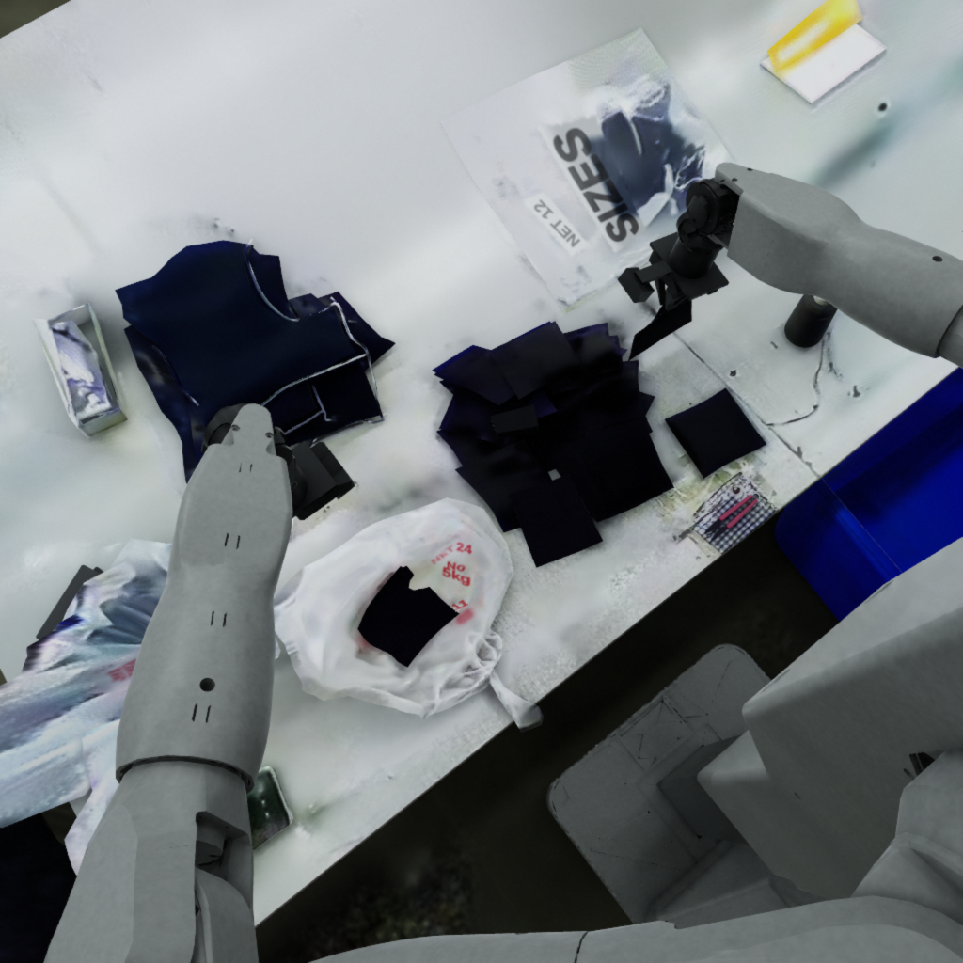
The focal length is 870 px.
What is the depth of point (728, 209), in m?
1.06
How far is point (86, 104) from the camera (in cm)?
165.9
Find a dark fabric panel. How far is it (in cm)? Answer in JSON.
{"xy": [228, 313], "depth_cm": 139.2}
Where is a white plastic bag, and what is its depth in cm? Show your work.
Position in the image: (457, 671)
Edge pixels: (288, 655), (498, 612)
Size in the image = √((498 - 288)² + (655 - 612)²) = 214 px
Real size ≈ 30.0 cm
Distance = focal length · real size / size in the image = 870 · 30.0 / 214 = 122.0 cm
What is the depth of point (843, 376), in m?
1.39
